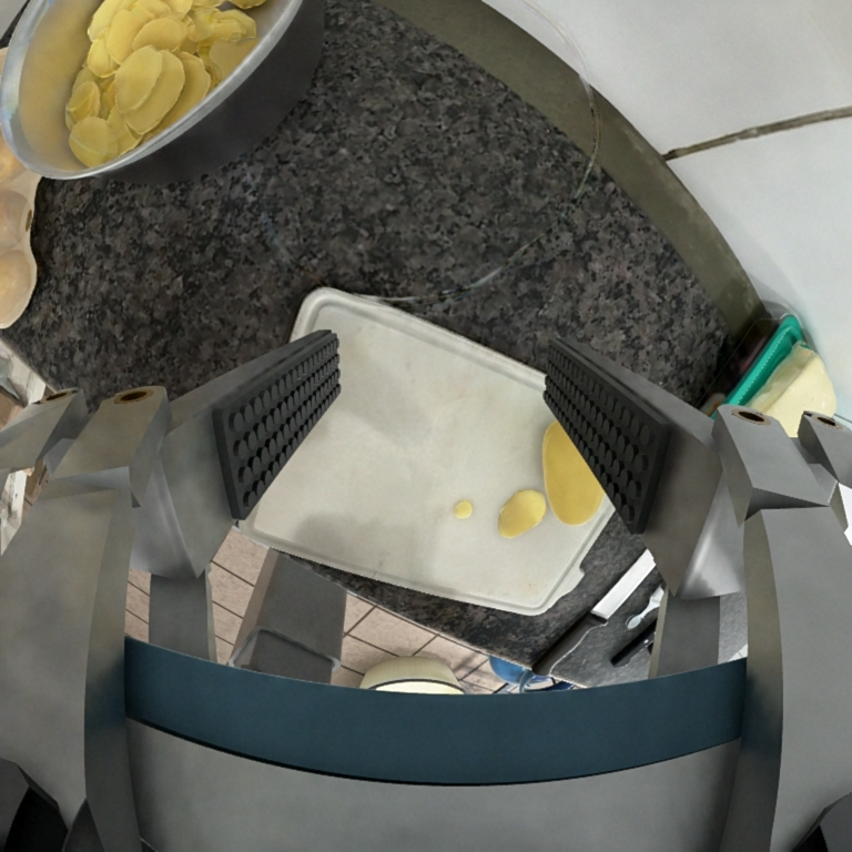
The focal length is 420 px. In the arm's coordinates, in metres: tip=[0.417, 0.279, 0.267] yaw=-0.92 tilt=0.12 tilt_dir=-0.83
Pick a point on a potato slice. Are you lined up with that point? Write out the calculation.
Potato slice: at (138, 87)
Going straight down, the gripper lands at: (412, 306)
Offset right in the picture ≈ -0.213 m
Offset up in the picture ≈ 0.194 m
Picture right, in the arm's axes = (cos(yaw), sin(yaw)) = (cos(-0.92), sin(-0.92)) = (0.606, -0.796)
Picture up, in the arm's axes = (-sin(yaw), cos(yaw)) = (0.796, 0.606)
Move = offset right * picture right + offset up * picture up = -0.213 * (0.606, -0.796) + 0.194 * (0.796, 0.606) = (0.025, 0.287) m
Goal = tip + move = (0.417, 0.279) + (0.025, 0.287) = (0.442, 0.566) m
Distance to move = sqrt(0.025^2 + 0.287^2) = 0.288 m
Lined up (within 0.02 m)? 0.288 >= 0.02, so no
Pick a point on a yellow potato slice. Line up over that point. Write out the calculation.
Yellow potato slice: at (513, 525)
Going straight down, the gripper lands at: (412, 306)
Offset right in the picture ≈ 0.103 m
Offset up in the picture ≈ -0.210 m
Picture right, in the arm's axes = (cos(yaw), sin(yaw)) = (cos(-0.92), sin(-0.92)) = (0.606, -0.796)
Picture up, in the arm's axes = (-sin(yaw), cos(yaw)) = (0.796, 0.606)
Move = offset right * picture right + offset up * picture up = 0.103 * (0.606, -0.796) + (-0.210) * (0.796, 0.606) = (-0.105, -0.209) m
Goal = tip + move = (0.417, 0.279) + (-0.105, -0.209) = (0.312, 0.070) m
Distance to move = sqrt((-0.105)^2 + (-0.209)^2) = 0.234 m
Lined up before the move (within 0.02 m)? 0.234 >= 0.02, so no
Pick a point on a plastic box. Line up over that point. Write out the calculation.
Plastic box: at (759, 344)
Going straight down, the gripper lands at: (412, 306)
Offset right in the picture ≈ 0.356 m
Offset up in the picture ≈ -0.005 m
Picture right, in the arm's axes = (cos(yaw), sin(yaw)) = (cos(-0.92), sin(-0.92)) = (0.606, -0.796)
Picture up, in the arm's axes = (-sin(yaw), cos(yaw)) = (0.796, 0.606)
Move = offset right * picture right + offset up * picture up = 0.356 * (0.606, -0.796) + (-0.005) * (0.796, 0.606) = (0.212, -0.286) m
Goal = tip + move = (0.417, 0.279) + (0.212, -0.286) = (0.629, -0.007) m
Distance to move = sqrt(0.212^2 + (-0.286)^2) = 0.356 m
Lined up before the move (within 0.02 m)? 0.356 >= 0.02, so no
